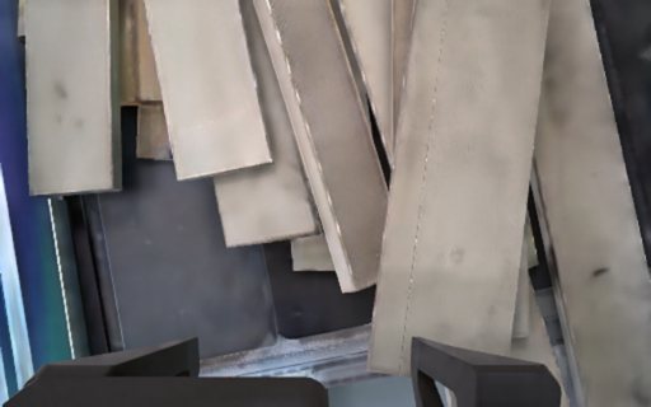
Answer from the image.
For this frame, decide whether the end effector is aligned with the narrow pale board seen at [307, 93] to within 40 mm.
Answer:
No.
For this frame, decide whether the end effector is aligned with the pale board seen at [248, 195] to within 27 mm.
Answer:
No.
how about the short pale board seen at [232, 120], up or down from the gripper axis in the gripper cam? Reply in plain English.
Answer:
Go up.
Tell me the gap between the fingertips and the surface at [574, 145]. In mm, please. Reply in plain English.
Answer:
272 mm, roughly.
In the wrist view, how should the gripper be shifted to sit in line with the surface at [22, 89] in mm? Reply in plain English.
Answer:
214 mm left and 93 mm up in the gripper frame.
how much do we translate the arm in the plane perpendicular to the gripper's axis to target the surface at [476, 247]
In mm, please. Reply in plain English.
Answer:
Move 96 mm right and 4 mm up.
how far in front of the tool tip is the narrow pale board seen at [307, 93], along the approach
In mm, please. Reply in plain English.
Answer:
174 mm more.
